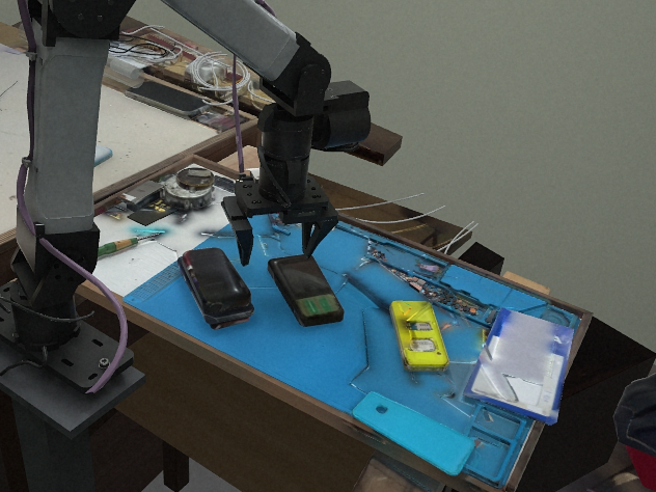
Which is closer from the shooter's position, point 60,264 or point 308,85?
point 60,264

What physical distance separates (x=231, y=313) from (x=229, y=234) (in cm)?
20.7

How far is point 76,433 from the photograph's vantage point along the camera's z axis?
29.64 inches

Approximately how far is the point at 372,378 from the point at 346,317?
0.365ft

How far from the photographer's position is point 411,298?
1.003 meters

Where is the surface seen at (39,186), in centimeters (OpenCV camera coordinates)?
(-27.0, -5.6, 70.3)

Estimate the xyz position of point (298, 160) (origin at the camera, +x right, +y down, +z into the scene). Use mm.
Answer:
(-34, -97, 852)

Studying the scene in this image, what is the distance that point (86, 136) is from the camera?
27.46 inches

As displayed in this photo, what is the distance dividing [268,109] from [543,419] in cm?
45.7

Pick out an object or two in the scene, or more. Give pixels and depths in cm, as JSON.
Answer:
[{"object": "round metal tin", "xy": [173, 192], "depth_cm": 113.2}, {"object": "cyan phone back cover", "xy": [420, 428], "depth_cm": 80.2}, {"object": "small round tin", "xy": [190, 176], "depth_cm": 115.6}, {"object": "black phone", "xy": [304, 272], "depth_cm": 100.2}, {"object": "translucent plastic cylinder", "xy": [117, 72], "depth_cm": 144.1}]

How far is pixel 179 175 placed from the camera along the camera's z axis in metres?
1.157

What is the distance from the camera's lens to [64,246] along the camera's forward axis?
2.405 ft

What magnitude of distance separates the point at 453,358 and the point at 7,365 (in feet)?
1.666

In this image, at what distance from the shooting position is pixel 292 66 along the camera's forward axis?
0.774m

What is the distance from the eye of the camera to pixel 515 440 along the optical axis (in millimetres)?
805

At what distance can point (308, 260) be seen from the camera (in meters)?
1.027

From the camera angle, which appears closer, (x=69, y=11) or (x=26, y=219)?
(x=69, y=11)
